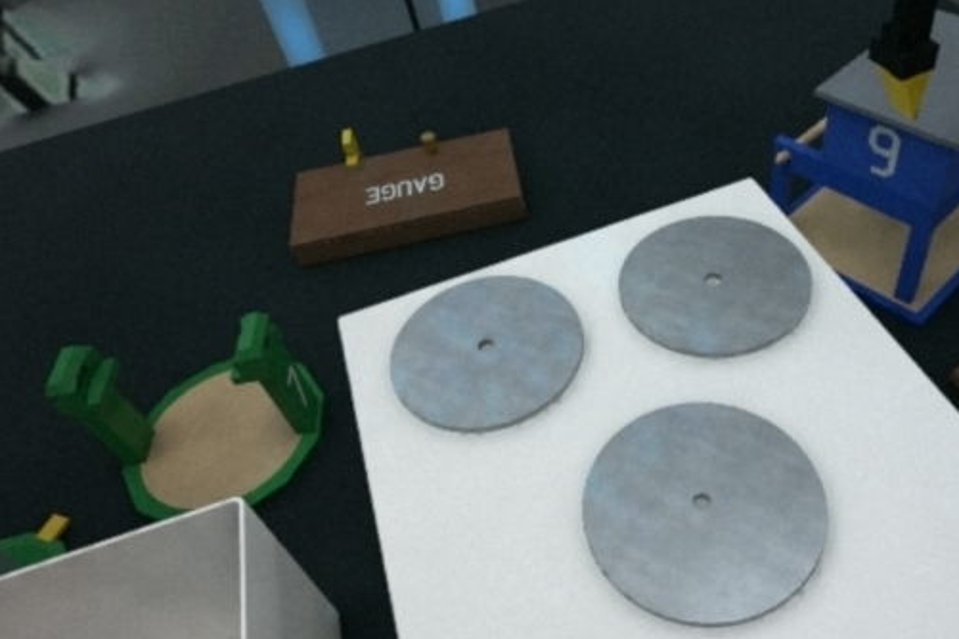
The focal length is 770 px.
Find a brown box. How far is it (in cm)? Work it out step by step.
Pixel: (460, 196)
Edges: (293, 206), (512, 158)
Span in the image = sqrt((512 - 293)^2 + (206 - 158)^2) = 224 px
Physical span ≈ 21.6 cm
Depth = focal length * physical span / span in the image = 770 * 21.6 / 224 = 74.2 cm
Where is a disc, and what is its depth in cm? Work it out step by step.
Pixel: (680, 574)
Edges: (581, 514), (826, 514)
Span in the image = 826 - 581 = 245 px
Physical span ≈ 10.9 cm
Depth = focal length * physical span / span in the image = 770 * 10.9 / 245 = 34.3 cm
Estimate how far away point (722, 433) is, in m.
0.373
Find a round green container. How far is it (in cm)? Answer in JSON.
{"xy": [265, 431], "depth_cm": 58.9}
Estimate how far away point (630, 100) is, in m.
0.845
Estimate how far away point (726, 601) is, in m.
0.319
